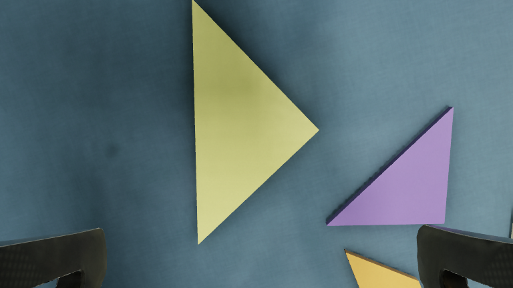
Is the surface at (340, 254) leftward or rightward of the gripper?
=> Right.
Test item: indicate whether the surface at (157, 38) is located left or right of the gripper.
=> Left.
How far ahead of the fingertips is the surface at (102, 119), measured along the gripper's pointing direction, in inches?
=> ~3.1 inches.
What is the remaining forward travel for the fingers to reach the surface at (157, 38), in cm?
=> ~8.2 centimetres.
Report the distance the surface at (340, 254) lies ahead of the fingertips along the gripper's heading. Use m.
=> ~0.075 metres.
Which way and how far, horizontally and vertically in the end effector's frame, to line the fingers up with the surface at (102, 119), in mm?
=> Left by 78 millimetres; up by 25 millimetres.
